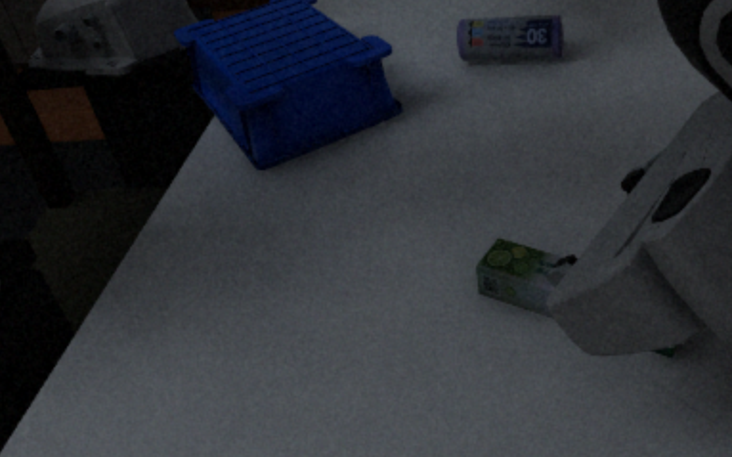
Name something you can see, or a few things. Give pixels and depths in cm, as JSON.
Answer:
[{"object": "blue container", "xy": [255, 60], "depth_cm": 77.6}, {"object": "purple cylinder", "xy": [515, 31], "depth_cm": 80.2}]

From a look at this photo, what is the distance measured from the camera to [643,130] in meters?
0.688

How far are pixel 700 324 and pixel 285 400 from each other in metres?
0.279

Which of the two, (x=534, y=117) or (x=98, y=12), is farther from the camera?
(x=98, y=12)

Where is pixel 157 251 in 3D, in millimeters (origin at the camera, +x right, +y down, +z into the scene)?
(-178, 19, 677)

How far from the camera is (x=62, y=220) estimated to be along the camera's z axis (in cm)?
106.5

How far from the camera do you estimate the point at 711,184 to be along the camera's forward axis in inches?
12.63

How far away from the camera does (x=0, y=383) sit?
0.645m

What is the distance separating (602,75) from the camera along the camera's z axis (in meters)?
0.778

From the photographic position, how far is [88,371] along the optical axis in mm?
578

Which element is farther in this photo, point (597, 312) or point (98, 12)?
point (98, 12)

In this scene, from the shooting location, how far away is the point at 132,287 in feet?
2.114

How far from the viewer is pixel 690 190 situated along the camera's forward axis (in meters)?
0.329

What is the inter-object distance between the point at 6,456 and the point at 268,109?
0.353 meters

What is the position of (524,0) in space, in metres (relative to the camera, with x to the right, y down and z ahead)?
(0.203, -0.291, 0.958)

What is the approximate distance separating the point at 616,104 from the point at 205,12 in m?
0.595

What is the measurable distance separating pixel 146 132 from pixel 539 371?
2.308ft

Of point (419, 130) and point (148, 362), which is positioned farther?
point (419, 130)
